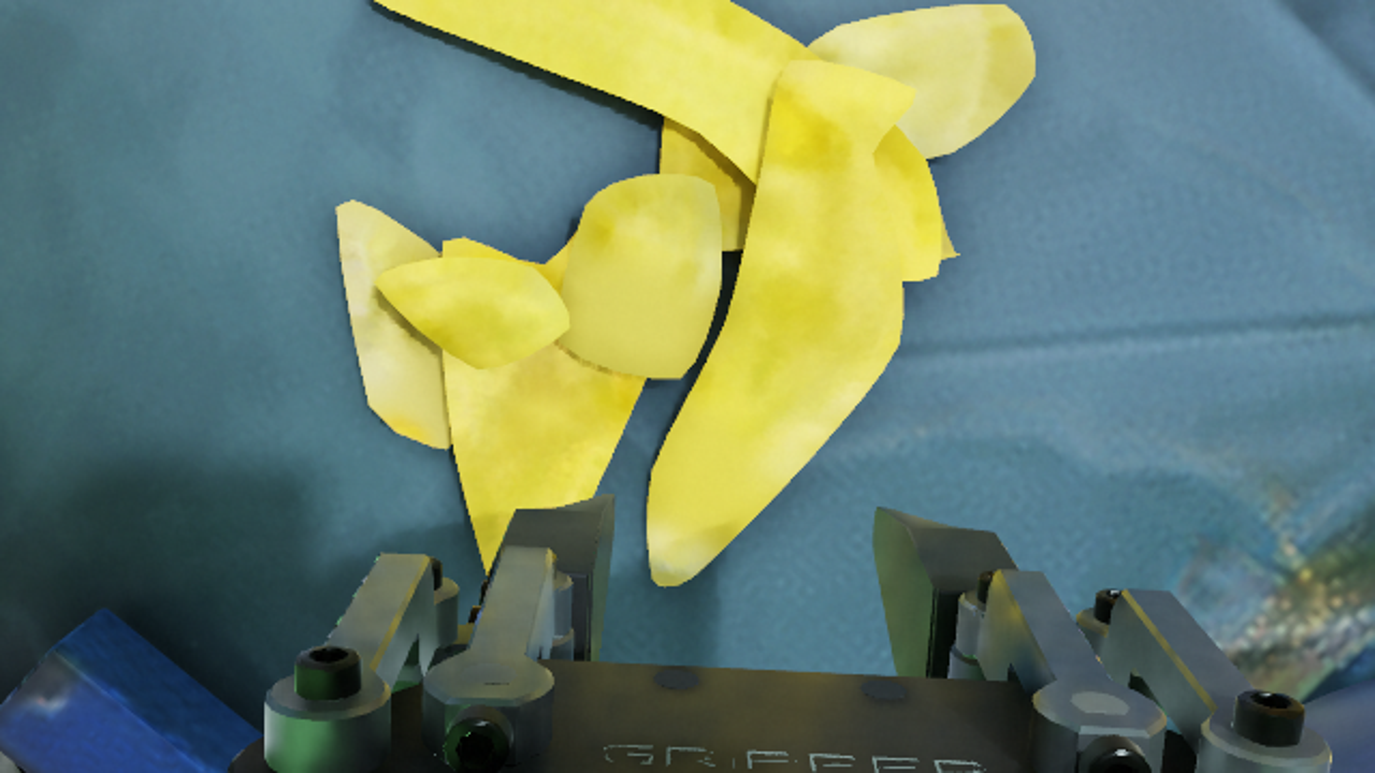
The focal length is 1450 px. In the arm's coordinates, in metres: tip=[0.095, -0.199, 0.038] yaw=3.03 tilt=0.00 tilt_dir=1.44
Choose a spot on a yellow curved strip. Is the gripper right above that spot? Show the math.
Yellow curved strip: pixel (804, 305)
Where the gripper would land: (736, 436)
Gap right in the picture ≈ 0.011 m
Gap up in the picture ≈ 0.028 m
Picture right, in the arm's axes = (cos(yaw), sin(yaw)) = (cos(3.03), sin(3.03)) = (-0.994, 0.111)
Picture up, in the arm's axes = (-sin(yaw), cos(yaw)) = (-0.111, -0.994)
Move = gap right × picture right + gap up × picture up = 0.011 × (-0.994, 0.111) + 0.028 × (-0.111, -0.994) = (-0.014, -0.027) m
Goal = tip + move = (0.095, -0.199) + (-0.014, -0.027) = (0.081, -0.226) m
Length of the move = √((-0.014)² + (-0.027)²) = 0.030 m
Lined up (within 0.02 m)? 0.030 ≥ 0.02, so no
